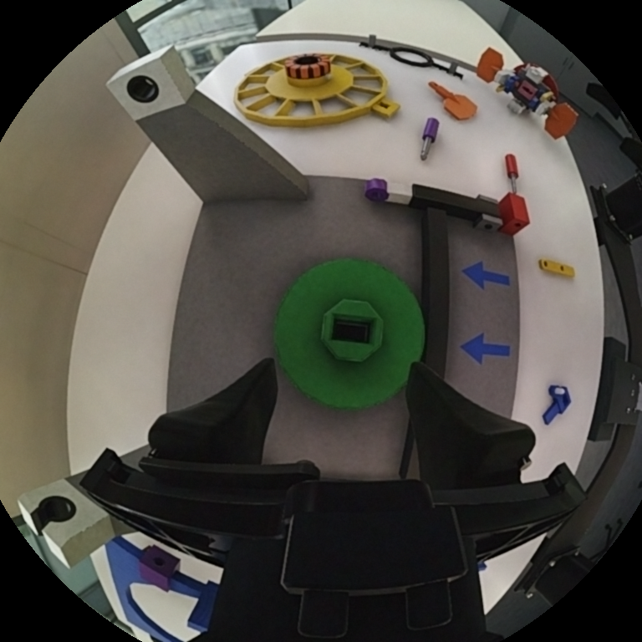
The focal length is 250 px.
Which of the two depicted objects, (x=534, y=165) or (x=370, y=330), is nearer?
(x=370, y=330)

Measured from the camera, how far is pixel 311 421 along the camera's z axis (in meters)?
0.198

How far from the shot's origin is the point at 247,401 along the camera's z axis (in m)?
0.080

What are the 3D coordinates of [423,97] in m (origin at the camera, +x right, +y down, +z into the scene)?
(0.152, -0.333, 0.250)

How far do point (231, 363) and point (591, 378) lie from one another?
43.5 cm

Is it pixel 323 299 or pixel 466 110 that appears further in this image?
pixel 466 110

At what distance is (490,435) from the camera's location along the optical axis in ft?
0.165

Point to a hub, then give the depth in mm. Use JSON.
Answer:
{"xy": [512, 108], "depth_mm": 240}

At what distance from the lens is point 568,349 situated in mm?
197

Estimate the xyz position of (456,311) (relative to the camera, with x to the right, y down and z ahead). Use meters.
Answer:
(0.120, -0.009, 0.203)

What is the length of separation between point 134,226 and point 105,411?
234 millimetres

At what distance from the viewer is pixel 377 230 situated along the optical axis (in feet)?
0.707

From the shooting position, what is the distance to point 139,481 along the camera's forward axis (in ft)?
0.168

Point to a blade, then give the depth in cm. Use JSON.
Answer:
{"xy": [459, 105], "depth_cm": 23.6}

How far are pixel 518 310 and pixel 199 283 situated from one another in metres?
0.313

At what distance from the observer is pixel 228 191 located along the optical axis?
21.1 centimetres

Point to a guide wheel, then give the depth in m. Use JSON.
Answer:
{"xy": [316, 71], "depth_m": 0.215}

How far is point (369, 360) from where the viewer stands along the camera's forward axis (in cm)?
17.1

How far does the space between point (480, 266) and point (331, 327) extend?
0.165 m

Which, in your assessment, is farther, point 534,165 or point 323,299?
point 534,165
